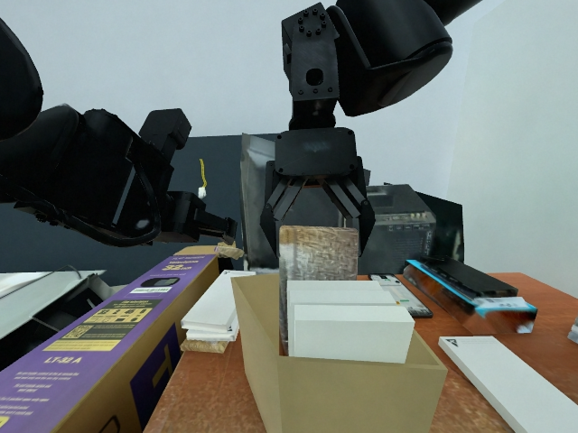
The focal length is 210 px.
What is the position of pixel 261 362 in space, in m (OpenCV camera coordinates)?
(-0.029, 0.145, 0.211)

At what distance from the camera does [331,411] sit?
6.99 inches

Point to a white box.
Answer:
[378, 342]

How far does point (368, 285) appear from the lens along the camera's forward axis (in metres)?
0.199

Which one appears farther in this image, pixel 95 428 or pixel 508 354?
pixel 508 354

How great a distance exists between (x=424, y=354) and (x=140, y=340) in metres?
0.349

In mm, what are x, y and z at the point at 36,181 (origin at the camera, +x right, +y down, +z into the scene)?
(-156, -21, 120)

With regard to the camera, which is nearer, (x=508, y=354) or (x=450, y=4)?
(x=450, y=4)

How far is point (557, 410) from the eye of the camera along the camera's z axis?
0.267m

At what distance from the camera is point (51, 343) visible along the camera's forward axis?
285 millimetres

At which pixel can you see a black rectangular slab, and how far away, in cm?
[458, 276], 45.8 cm

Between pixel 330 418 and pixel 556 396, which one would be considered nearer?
pixel 330 418

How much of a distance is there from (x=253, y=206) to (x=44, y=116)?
0.427 meters

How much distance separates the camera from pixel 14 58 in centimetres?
9.8

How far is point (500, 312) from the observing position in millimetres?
386

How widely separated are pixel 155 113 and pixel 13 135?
0.187 meters

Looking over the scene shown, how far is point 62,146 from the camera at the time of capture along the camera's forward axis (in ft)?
0.423

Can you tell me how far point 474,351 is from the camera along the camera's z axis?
34.2 cm

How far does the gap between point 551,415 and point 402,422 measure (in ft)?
0.740
